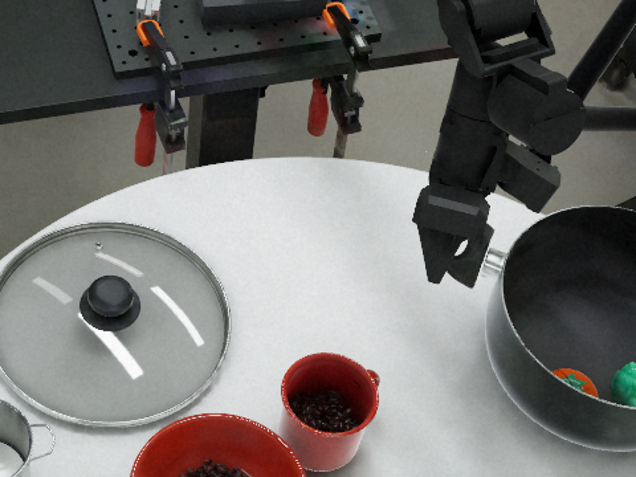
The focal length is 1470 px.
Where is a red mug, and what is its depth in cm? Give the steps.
Location: (342, 449)
Edges: (280, 389), (364, 432)
Size in the image = √((364 - 280)² + (432 - 389)²) = 94 px
True size ≈ 8.7 cm
Depth = focal length · true size / size in the image = 1470 · 8.7 / 94 = 136.1 cm
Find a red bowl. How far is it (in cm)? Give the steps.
Location: (259, 456)
Edges: (144, 445), (288, 445)
Size in the image = 288 - 144 = 144 px
True size ≈ 13.2 cm
Depth = focal length · true size / size in the image = 1470 · 13.2 / 144 = 134.8 cm
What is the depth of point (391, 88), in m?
2.764
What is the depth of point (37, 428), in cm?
139.9
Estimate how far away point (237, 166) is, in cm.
162.1
